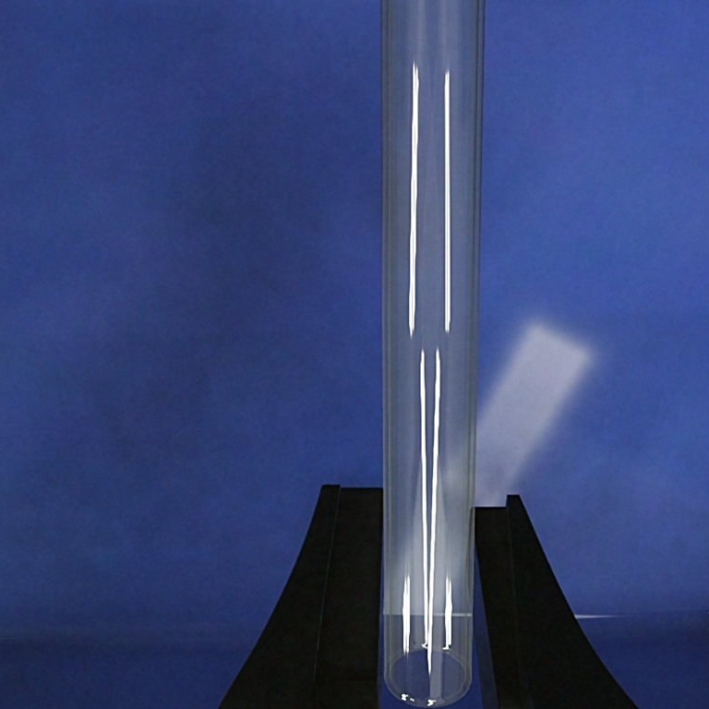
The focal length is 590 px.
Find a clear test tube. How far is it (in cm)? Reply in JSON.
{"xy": [452, 61], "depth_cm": 9.8}
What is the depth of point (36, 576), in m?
0.171
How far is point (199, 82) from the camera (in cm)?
14.9
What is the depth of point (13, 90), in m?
0.148
